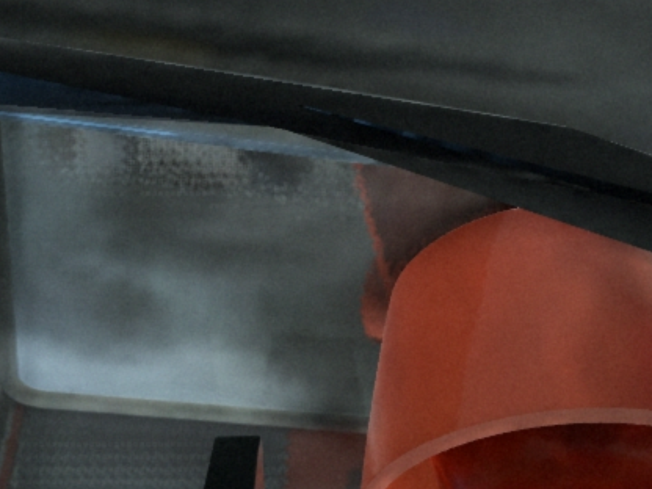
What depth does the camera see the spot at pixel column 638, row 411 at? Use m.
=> About 0.134 meters.
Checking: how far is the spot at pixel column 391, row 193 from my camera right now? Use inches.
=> It's about 6.3 inches away.
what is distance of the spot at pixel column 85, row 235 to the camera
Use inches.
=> Close to 6.6 inches.
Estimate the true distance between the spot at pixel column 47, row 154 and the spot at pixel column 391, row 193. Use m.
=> Around 0.051 meters, point to point.
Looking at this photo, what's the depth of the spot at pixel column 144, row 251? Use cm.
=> Roughly 17.0 centimeters.
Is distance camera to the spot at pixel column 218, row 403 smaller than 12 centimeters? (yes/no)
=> no
